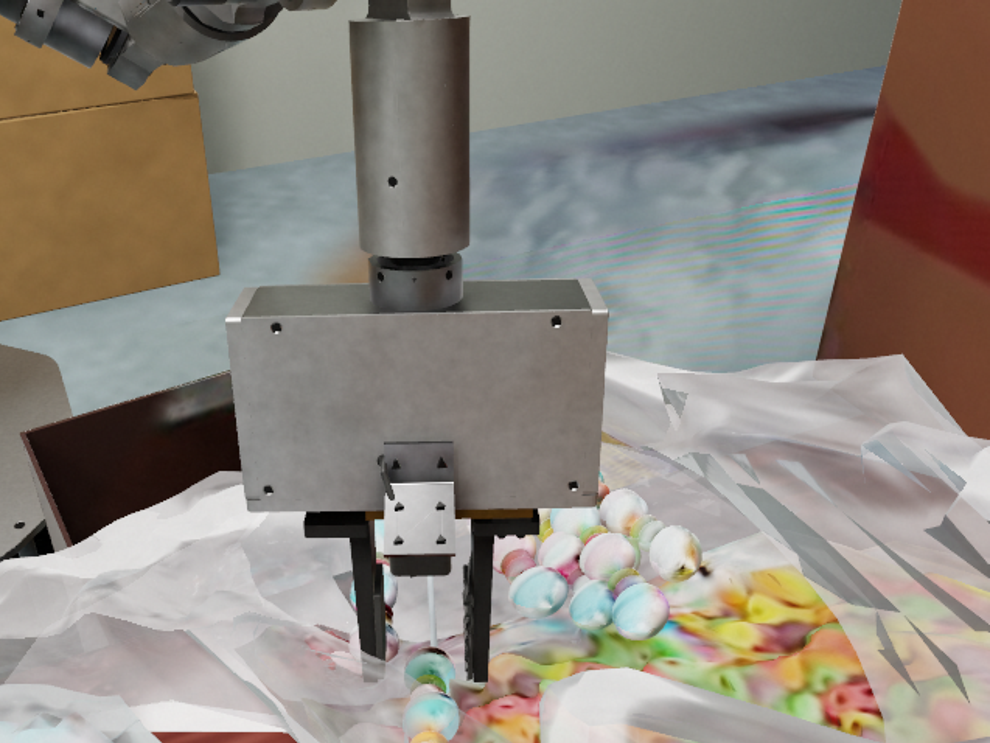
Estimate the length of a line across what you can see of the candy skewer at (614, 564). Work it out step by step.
Physical size ~ 2.6 cm
Opposite edges: (592, 579), (634, 551)
Size in the image = sqrt((634 - 592)**2 + (579 - 551)**2) = 50 px
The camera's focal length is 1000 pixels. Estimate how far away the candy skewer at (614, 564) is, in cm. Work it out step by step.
Depth = focal length * physical size / size in the image = 1000 * 2.6 / 50 = 52.0 cm
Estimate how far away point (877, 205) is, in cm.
69.5
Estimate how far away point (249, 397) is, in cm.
38.6
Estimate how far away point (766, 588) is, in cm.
53.7
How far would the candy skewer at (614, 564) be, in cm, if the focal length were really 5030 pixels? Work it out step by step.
Depth = focal length * physical size / size in the image = 5030 * 2.6 / 50 = 261.6 cm
